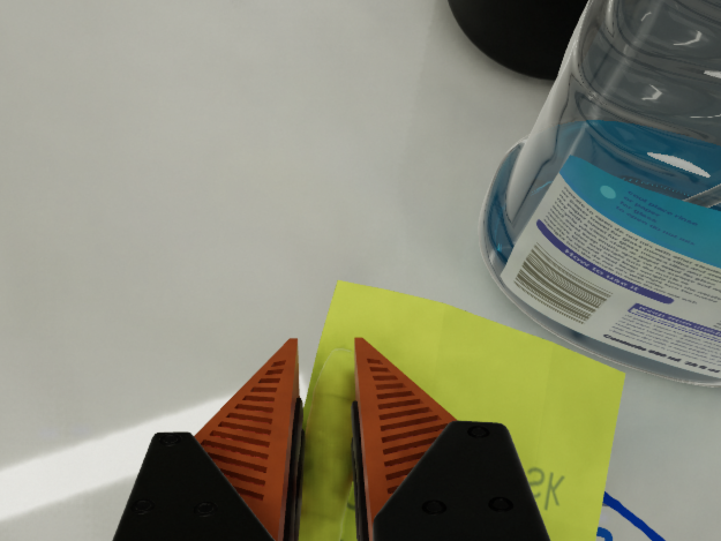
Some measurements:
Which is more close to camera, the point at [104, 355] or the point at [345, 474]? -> That's the point at [345, 474].
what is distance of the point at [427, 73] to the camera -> Looks like 0.354 metres.
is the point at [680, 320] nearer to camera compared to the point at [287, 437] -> no
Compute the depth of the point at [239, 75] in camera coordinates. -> I'd say 0.351 metres.
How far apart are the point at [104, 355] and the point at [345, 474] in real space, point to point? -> It comes to 0.150 metres.
